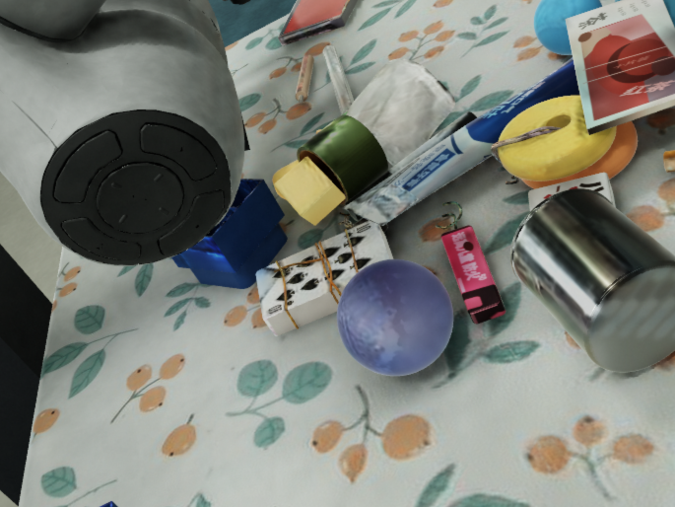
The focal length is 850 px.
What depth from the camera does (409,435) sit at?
1.487ft

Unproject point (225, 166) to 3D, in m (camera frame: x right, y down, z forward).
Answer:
(-0.042, -0.033, 0.317)

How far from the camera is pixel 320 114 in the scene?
780 mm

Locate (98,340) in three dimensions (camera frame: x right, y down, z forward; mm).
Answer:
(-185, 67, 654)

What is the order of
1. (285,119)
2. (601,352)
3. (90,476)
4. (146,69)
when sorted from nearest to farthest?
1. (146,69)
2. (601,352)
3. (90,476)
4. (285,119)

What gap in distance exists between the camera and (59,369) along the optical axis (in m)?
0.647

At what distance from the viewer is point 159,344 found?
2.018ft

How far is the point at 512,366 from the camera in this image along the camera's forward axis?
45.8cm

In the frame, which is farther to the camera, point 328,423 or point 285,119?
point 285,119

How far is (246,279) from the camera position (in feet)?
2.021

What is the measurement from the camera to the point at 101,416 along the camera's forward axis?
58.0 centimetres

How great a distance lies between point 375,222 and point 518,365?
0.164 meters

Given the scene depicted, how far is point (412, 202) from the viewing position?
57.8 centimetres

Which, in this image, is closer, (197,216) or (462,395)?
(197,216)

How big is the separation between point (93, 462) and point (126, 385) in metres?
0.064

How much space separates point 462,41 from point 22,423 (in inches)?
25.56

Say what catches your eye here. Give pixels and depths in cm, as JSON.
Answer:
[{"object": "playing cards", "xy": [324, 273], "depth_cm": 56.3}, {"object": "red flat box", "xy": [316, 9], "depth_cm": 95.1}, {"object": "small thin stick", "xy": [300, 95], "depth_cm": 81.0}, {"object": "silver metal can", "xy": [631, 293], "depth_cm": 38.9}, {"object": "purple ball", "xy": [402, 299], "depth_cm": 44.9}, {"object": "yellow cube block", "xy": [300, 185], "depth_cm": 61.9}]

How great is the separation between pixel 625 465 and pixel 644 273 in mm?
87
